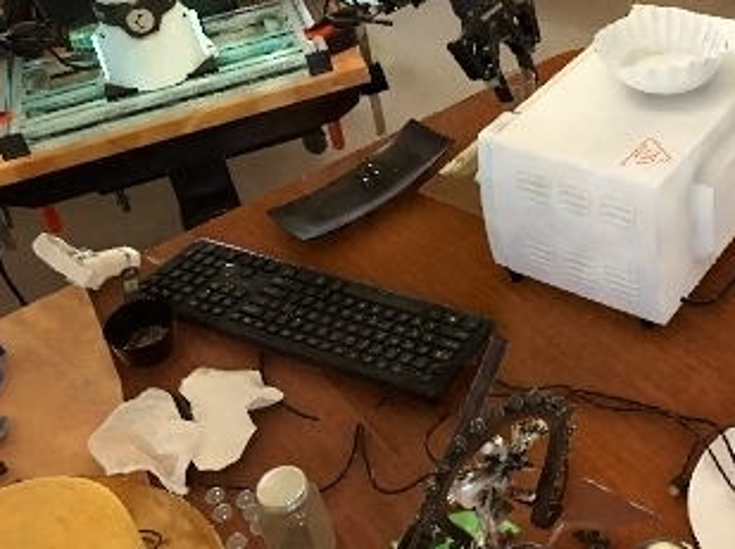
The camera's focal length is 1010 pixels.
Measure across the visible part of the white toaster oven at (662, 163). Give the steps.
Real size ≈ 27.5 cm
Opposite edges: (563, 67), (734, 234)
Size in pixels = √((734 - 563)² + (234 - 67)²) = 239 px
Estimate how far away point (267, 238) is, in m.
1.327
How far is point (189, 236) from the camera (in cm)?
135.3
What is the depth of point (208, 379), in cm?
108.5
